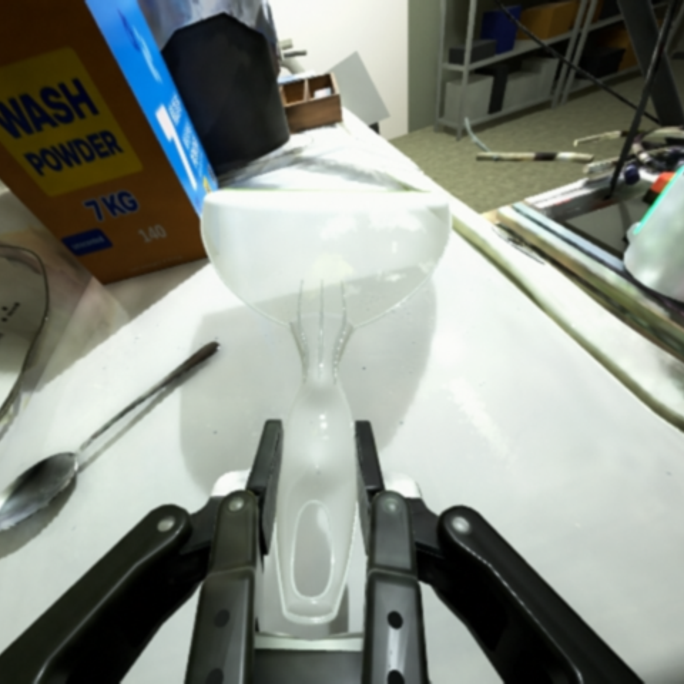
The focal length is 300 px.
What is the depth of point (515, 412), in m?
0.19
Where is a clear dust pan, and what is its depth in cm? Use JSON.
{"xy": [384, 258], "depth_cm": 16.0}
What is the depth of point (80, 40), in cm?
23.8
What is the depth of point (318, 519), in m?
0.17
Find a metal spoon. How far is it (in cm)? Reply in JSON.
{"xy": [44, 490], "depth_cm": 21.4}
